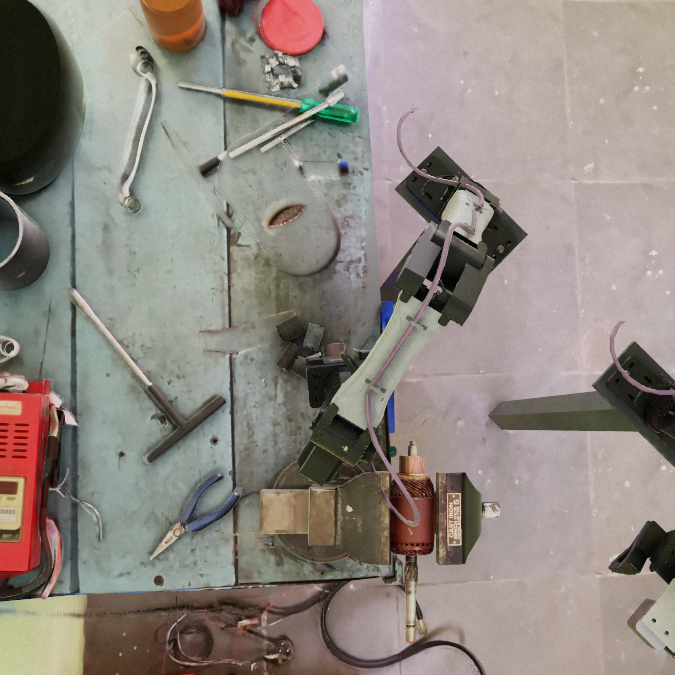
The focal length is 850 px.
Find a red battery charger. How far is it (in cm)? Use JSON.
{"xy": [17, 477], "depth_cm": 125.0}
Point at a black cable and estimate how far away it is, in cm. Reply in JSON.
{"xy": [470, 656], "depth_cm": 219.5}
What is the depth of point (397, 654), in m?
2.283
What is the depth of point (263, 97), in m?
1.397
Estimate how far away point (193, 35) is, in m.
1.371
